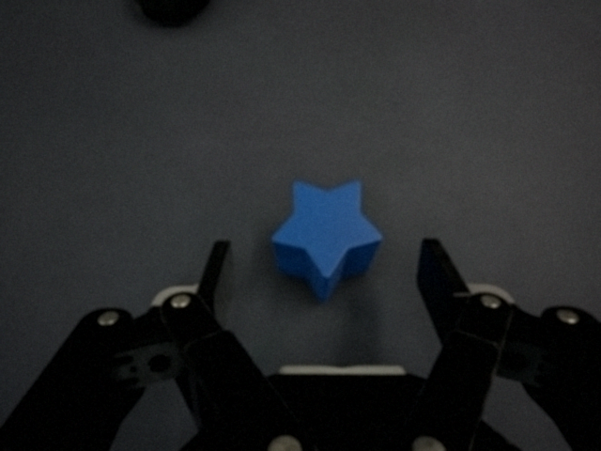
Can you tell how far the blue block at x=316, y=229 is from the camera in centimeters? 16.6 cm.
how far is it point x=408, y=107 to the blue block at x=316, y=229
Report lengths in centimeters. 11.5 cm.
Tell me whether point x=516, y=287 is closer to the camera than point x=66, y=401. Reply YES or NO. NO.
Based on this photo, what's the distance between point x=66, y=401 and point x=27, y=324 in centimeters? 12.8 cm.
